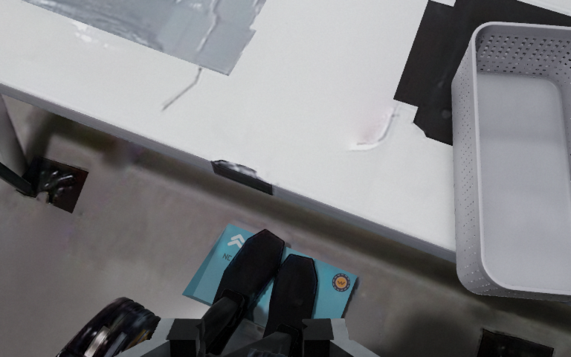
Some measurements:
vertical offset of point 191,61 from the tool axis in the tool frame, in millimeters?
up 97

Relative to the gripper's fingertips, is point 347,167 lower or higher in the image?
higher

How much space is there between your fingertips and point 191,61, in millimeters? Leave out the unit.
253

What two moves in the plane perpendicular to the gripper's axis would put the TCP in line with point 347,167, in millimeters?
right 54 / up 25

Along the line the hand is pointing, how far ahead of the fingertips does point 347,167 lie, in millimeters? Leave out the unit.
182

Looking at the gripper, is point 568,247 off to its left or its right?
right

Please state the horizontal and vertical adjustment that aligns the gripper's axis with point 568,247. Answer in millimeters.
right 196 / down 22

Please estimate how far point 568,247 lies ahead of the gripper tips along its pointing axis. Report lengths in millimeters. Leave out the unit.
151

